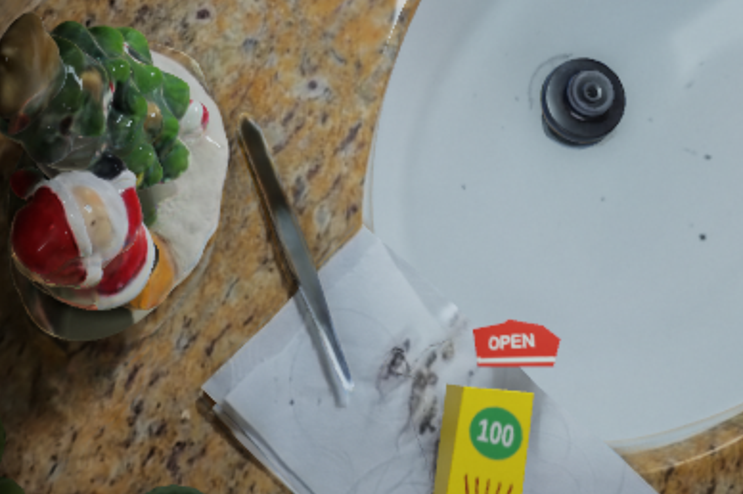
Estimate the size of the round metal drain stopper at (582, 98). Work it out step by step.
Real size ≈ 4.9 cm
Opposite edges: (553, 70), (613, 129)
Size in pixels = √((613 − 553)² + (129 − 70)²) = 84 px
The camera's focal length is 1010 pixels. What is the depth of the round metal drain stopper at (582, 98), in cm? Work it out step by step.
Depth = focal length × real size / size in pixels = 1010 × 4.9 / 84 = 58.9 cm
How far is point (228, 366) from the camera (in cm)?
39.0
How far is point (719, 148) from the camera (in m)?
0.57
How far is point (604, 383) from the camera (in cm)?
49.4
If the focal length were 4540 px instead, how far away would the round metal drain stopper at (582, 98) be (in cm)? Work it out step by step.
Depth = focal length × real size / size in pixels = 4540 × 4.9 / 84 = 264.8 cm
